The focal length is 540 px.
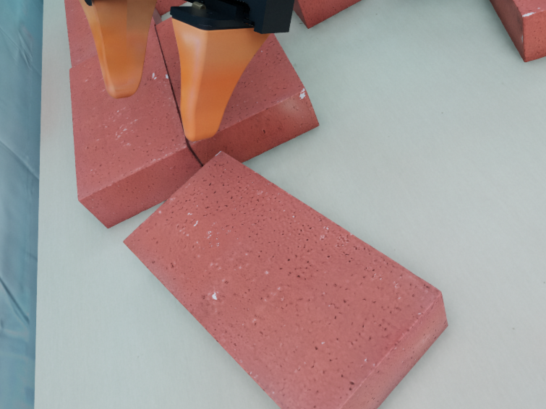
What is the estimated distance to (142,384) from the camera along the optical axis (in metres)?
0.431

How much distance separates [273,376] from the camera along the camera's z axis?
1.125 feet

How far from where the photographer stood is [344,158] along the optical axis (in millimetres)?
497

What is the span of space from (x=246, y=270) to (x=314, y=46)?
317 millimetres

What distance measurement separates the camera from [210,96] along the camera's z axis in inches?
11.59

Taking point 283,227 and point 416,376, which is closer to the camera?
point 416,376

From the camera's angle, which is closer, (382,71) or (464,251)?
(464,251)

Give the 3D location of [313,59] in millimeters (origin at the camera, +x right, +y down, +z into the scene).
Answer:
(44, -159, 598)

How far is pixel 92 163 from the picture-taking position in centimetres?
54.0

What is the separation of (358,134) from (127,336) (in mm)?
275

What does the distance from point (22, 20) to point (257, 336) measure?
2.621 feet

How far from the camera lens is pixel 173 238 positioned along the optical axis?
44.3 cm

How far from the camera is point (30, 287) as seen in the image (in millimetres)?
600

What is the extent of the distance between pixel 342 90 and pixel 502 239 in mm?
231

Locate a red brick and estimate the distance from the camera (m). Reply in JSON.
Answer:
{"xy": [348, 325], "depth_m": 0.345}

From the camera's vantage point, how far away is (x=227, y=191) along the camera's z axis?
1.487 ft

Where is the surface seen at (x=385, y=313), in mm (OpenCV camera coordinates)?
(71, 68, 341)

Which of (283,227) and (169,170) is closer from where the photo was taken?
(283,227)
